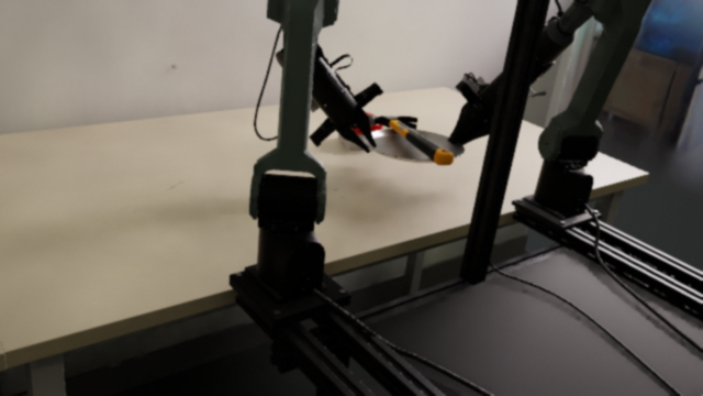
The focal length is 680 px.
1. Farther one, the point at (70,285) or the point at (386,283)?
a) the point at (386,283)
b) the point at (70,285)
a
2. Say whether the point at (80,366) is located less than 300 centimetres from the camera that shot this.
a) Yes
b) No
a
3. What's the camera depth reading for the point at (46,207)?
a) 49.5 centimetres
b) 111.1 centimetres
c) 74.1 centimetres
b
4. What's the z-distance of the point at (346,263) from the camera?
a) 108.1 centimetres
b) 163.7 centimetres
c) 248.0 centimetres
d) 71.3 centimetres
a
5. What depth would a depth sensor at the camera report for the point at (224,255)?
a) 50.2 centimetres
b) 103.8 centimetres
b
6. How far is the point at (245,261) from where the picture was taken?
a) 39.4 centimetres
b) 166.6 centimetres
c) 63.7 centimetres
d) 103.0 centimetres
d
7. Taking depth into account, what's the distance between the point at (70,285) and the point at (346,263)?
a) 40.8 centimetres
b) 12.0 centimetres
c) 22.1 centimetres
d) 6.5 centimetres
a
8. What's the straight distance from the point at (224,255) over to the point at (245,261)?
a) 3.5 centimetres
b) 6.4 centimetres
a
